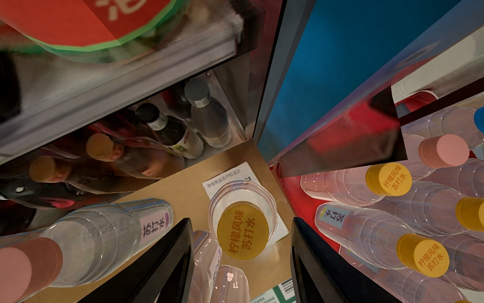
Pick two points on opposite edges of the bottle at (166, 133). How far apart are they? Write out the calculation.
Real span ≈ 5.3 cm
Edges: (161, 144), (176, 117)
Span in pixels = √((176 − 161)² + (144 − 117)²) = 31 px
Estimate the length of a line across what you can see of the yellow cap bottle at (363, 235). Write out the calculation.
Real span ≈ 5.8 cm
Edges: (355, 253), (377, 209)
Span in pixels = √((377 − 355)² + (253 − 209)²) = 49 px
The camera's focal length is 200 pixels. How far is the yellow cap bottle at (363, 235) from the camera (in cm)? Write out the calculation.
Distance from the camera = focal length × real span / span in pixels = 200 × 5.8 / 49 = 23.7 cm
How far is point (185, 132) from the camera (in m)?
0.336
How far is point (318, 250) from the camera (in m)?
0.067
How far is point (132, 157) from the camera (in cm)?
28.1
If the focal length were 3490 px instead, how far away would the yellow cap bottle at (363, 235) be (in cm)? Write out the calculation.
Distance from the camera = focal length × real span / span in pixels = 3490 × 5.8 / 49 = 413.1 cm
